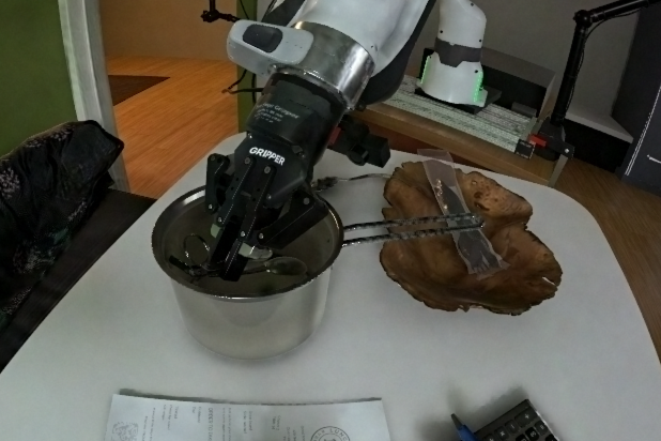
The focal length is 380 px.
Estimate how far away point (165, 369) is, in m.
0.33
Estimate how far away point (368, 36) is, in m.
0.29
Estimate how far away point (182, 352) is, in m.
0.34
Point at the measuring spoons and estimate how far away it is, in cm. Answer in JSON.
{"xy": [199, 270], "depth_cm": 30.8}
